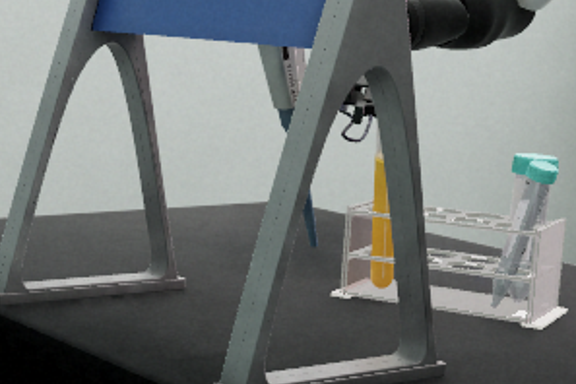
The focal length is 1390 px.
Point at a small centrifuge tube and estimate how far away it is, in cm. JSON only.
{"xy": [524, 220], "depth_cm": 103.0}
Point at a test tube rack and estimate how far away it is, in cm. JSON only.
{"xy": [547, 295], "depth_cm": 106.8}
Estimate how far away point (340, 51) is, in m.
0.789
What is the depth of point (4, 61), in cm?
254.8
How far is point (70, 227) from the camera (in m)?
1.383
